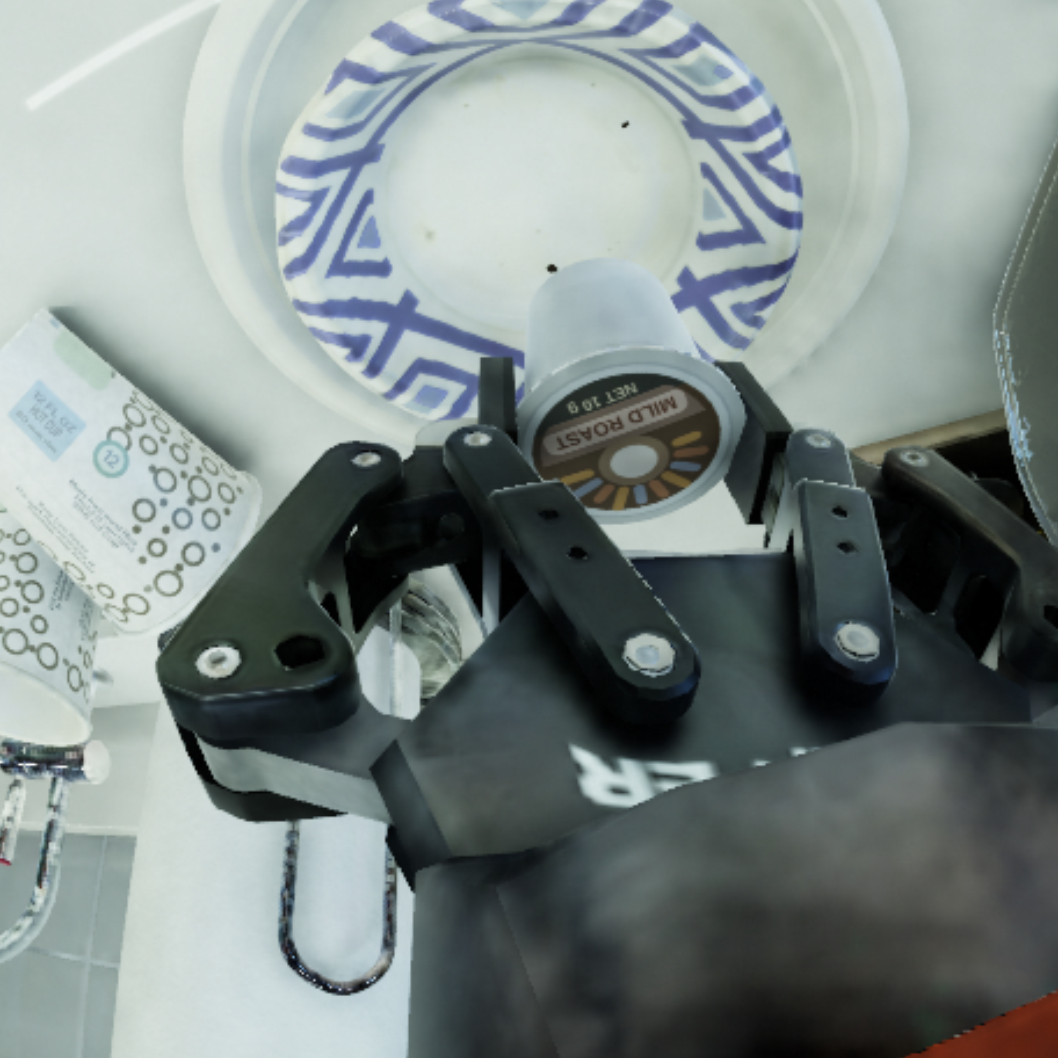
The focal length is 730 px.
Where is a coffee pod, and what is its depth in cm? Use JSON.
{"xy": [641, 377], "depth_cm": 13.5}
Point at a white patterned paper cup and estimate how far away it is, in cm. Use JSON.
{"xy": [63, 483], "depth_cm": 22.4}
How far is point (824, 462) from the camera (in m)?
0.117
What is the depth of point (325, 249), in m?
0.201
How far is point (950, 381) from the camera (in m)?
0.287
